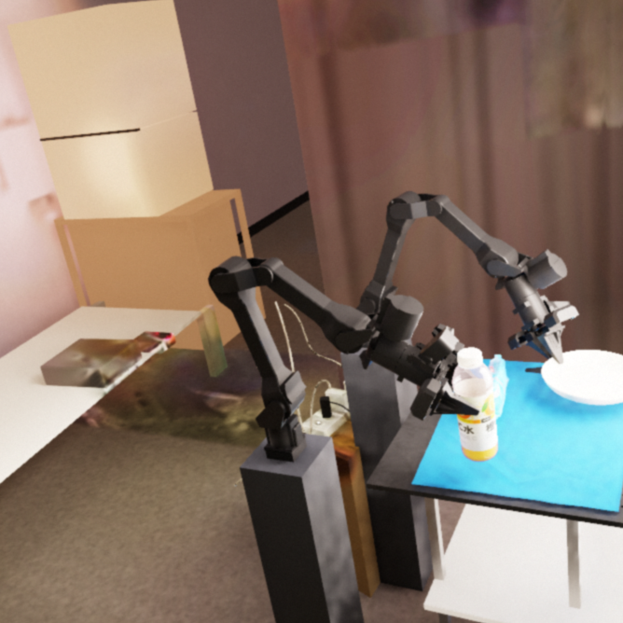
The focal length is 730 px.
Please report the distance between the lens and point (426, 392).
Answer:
~1.15 metres
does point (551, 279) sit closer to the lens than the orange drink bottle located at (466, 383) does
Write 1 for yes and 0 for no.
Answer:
0
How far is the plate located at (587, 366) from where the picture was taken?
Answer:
~1.52 metres
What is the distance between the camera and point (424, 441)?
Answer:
~1.41 metres
